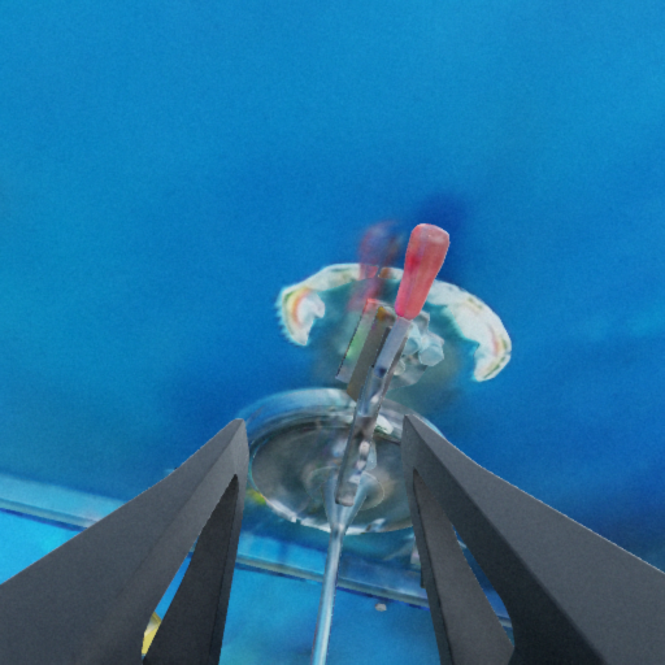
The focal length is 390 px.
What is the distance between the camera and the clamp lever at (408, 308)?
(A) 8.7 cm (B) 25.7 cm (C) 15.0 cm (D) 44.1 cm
C
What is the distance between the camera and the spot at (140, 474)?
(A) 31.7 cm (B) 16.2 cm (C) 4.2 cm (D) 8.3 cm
A
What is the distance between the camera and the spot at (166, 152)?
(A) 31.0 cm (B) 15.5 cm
B
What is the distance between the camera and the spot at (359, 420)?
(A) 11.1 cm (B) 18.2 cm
B
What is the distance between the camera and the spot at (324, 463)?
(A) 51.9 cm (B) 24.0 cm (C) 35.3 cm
B
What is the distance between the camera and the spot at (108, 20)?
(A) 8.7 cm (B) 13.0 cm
B
